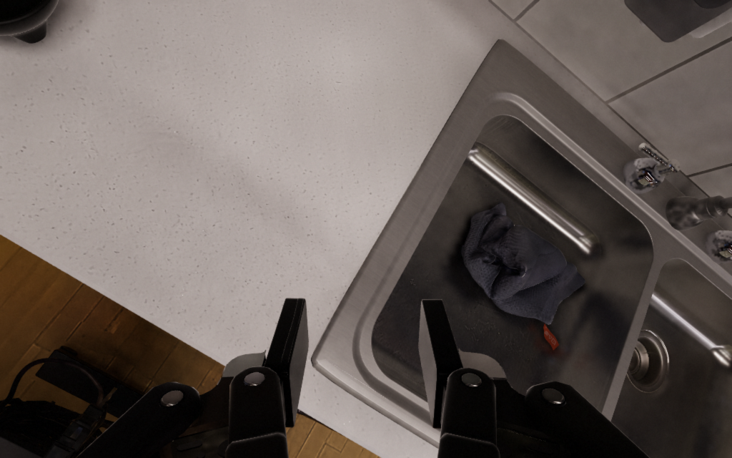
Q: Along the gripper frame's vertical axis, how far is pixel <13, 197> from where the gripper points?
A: Down: 4.4 cm.
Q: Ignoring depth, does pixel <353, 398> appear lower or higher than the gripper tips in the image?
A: Lower.
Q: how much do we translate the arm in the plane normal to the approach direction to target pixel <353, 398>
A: Left: 1.4 cm / down: 27.9 cm.
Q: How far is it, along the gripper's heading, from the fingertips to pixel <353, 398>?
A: Approximately 25.1 cm.
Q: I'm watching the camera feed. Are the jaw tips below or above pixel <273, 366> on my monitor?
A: Above.
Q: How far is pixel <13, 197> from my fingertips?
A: Approximately 43.0 cm.
